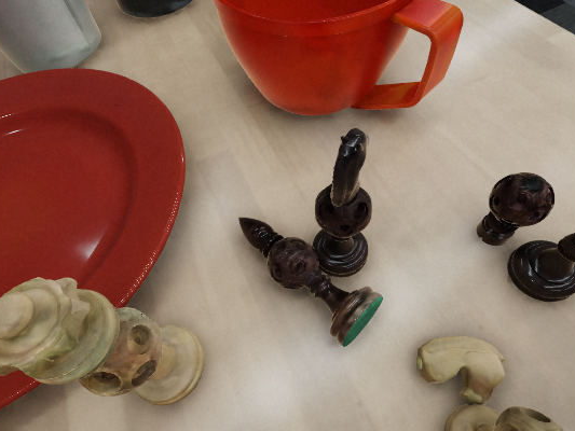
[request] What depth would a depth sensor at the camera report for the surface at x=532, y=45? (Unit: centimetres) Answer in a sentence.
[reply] The surface at x=532, y=45 appears at a camera distance of 27.6 cm.
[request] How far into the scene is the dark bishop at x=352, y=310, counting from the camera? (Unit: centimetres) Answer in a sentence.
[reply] In this image, the depth of the dark bishop at x=352, y=310 is roughly 15.2 cm.
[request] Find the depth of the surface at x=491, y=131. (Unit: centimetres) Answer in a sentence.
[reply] From the viewpoint of this photo, the surface at x=491, y=131 is 23.4 cm away.
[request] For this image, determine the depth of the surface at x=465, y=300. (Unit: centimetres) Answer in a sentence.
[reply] From the lens, the surface at x=465, y=300 is about 17.9 cm away.
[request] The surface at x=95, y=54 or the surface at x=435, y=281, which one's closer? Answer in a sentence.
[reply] Weighing the surface at x=435, y=281 against the surface at x=95, y=54 for camera distance, the nearer is the surface at x=435, y=281.
